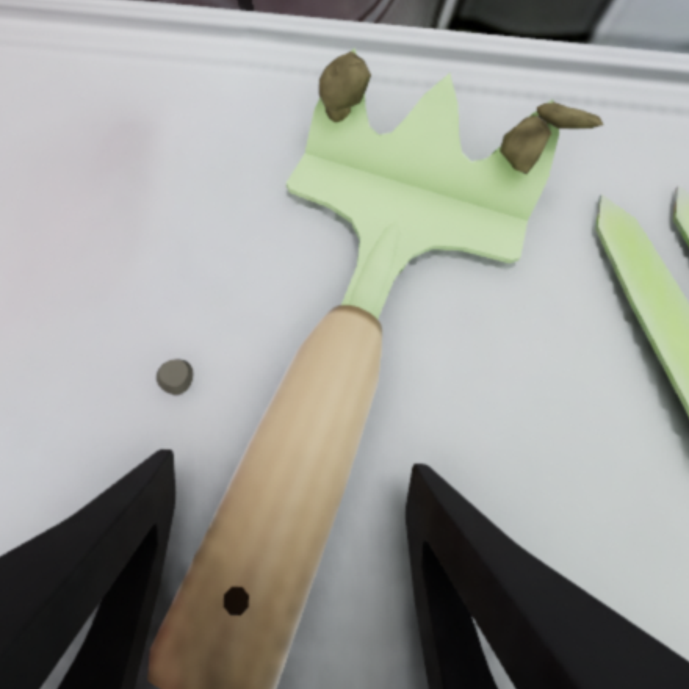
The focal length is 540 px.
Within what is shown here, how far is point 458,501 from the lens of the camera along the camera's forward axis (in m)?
0.097

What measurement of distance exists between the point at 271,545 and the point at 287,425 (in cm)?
2.3

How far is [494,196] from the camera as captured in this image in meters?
0.163

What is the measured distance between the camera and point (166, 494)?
0.107 m

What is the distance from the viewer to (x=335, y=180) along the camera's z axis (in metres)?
0.163

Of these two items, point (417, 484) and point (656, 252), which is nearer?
point (417, 484)

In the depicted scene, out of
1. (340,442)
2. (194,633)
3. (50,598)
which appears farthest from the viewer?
(340,442)

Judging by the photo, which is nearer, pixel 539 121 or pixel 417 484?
pixel 417 484

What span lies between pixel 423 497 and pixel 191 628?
46 millimetres

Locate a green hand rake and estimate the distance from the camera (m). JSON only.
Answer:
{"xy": [281, 473], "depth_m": 0.103}

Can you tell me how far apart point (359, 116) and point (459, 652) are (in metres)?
0.134

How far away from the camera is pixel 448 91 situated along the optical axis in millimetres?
150

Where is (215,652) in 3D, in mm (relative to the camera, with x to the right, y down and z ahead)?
(-21, 47, 86)

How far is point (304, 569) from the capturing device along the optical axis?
0.099 metres

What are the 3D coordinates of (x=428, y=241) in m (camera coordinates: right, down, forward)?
(0.022, -0.030, 0.155)

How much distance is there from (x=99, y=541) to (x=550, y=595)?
5.7cm

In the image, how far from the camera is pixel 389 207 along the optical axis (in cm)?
16.0

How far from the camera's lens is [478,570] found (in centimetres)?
8.0
